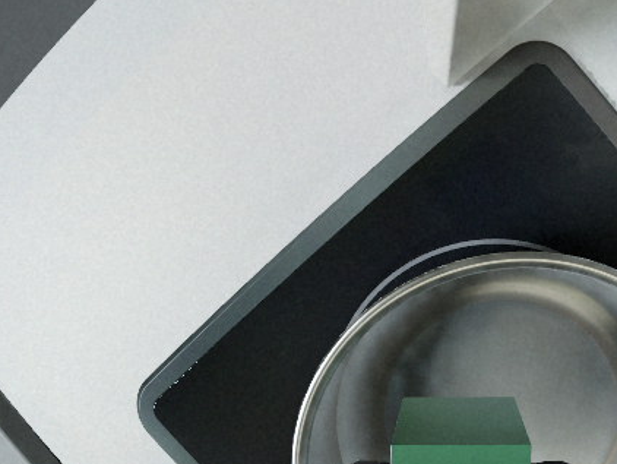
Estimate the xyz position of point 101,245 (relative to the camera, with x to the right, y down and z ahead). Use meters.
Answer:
(-0.073, 0.004, 0.247)

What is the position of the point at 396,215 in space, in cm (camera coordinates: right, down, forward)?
(2.8, -0.5, 22.4)

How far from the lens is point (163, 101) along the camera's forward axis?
0.24m

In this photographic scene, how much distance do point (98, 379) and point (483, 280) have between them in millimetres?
141

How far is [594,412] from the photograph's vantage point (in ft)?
0.71

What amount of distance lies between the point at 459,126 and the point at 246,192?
0.237ft

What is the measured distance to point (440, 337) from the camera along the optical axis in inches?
8.81

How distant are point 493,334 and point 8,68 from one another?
0.81m

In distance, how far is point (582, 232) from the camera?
0.21 meters

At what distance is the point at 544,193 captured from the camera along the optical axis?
0.21 meters

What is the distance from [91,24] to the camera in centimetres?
24.1

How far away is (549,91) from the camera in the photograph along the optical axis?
212 mm

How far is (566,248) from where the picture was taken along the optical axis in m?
0.21

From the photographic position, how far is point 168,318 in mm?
245

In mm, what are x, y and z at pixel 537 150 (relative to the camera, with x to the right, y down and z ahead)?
(71, -26, 214)
